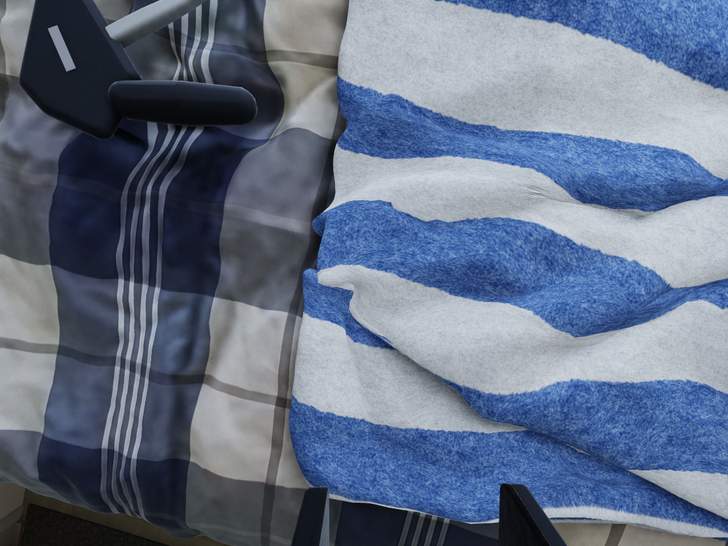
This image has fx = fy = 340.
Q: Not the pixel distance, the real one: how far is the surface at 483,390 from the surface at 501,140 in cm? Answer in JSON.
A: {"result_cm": 17.8}
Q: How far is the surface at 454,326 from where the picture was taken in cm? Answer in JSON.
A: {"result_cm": 24.4}
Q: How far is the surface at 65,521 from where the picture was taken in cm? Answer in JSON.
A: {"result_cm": 110.0}
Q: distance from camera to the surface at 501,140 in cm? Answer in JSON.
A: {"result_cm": 23.9}
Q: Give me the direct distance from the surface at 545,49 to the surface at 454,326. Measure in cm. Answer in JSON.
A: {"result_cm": 19.8}
